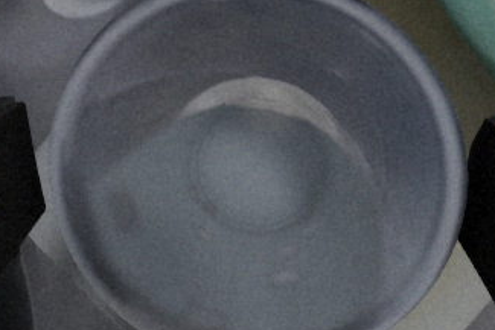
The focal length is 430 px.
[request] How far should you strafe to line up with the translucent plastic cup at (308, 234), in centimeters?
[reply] Just about 1.8 centimeters right.
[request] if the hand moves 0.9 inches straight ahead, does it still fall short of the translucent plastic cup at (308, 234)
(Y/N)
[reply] Y
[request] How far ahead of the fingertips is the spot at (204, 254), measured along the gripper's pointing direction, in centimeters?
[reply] 2.4 centimeters ahead.
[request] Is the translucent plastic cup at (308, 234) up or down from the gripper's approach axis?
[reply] It's down in the gripper's frame.
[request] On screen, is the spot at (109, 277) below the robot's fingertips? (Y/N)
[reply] Y.
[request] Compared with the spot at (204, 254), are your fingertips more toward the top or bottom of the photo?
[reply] The fingertips are nearer the top of the photo than the spot at (204, 254).
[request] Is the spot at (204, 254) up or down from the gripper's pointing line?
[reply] Go down.
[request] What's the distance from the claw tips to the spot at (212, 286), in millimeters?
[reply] Approximately 36 millimeters.
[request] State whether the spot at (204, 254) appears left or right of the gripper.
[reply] Pretty sure it's left.
